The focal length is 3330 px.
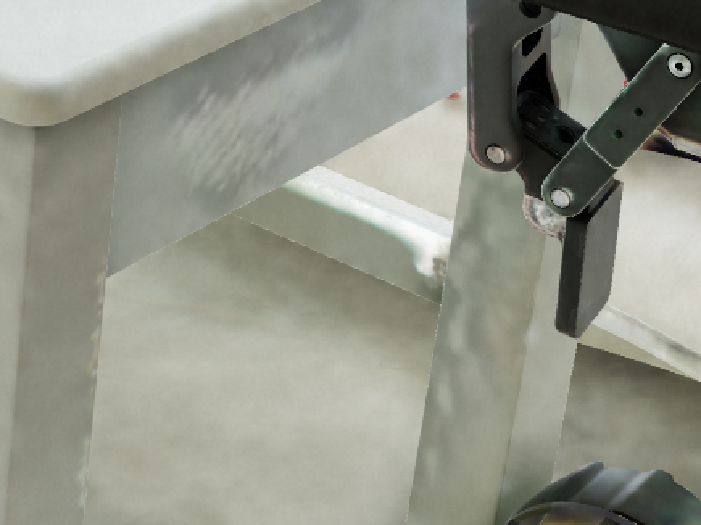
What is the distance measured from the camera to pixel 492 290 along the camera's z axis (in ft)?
3.203

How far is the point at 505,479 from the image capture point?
0.997 m

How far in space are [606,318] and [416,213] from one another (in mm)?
78

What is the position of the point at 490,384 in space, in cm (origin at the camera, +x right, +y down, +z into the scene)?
(4.2, 3.6, 98.7)

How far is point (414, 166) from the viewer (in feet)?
3.596

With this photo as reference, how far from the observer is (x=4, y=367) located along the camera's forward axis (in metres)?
0.767

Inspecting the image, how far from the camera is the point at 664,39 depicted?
671mm

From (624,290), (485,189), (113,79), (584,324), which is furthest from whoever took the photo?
(624,290)

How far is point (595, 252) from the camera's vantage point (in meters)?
0.833

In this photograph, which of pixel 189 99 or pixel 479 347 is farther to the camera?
pixel 479 347

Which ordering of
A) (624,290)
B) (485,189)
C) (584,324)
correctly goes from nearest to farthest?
(584,324) → (485,189) → (624,290)

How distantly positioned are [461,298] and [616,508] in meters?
0.077

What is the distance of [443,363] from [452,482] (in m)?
0.039

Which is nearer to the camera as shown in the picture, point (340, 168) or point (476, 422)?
point (476, 422)

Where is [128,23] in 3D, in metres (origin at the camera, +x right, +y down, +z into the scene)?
(-0.051, -0.055, 0.762)

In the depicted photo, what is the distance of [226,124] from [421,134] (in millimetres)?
302

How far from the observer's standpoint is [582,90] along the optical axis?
94.5 cm

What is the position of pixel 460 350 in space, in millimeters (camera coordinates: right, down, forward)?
(33, 26, 990)

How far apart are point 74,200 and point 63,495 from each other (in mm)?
81

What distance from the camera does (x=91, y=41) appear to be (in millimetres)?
752

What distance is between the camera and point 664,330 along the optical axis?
1.039 meters

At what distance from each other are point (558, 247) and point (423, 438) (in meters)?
0.081

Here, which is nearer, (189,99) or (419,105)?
(189,99)
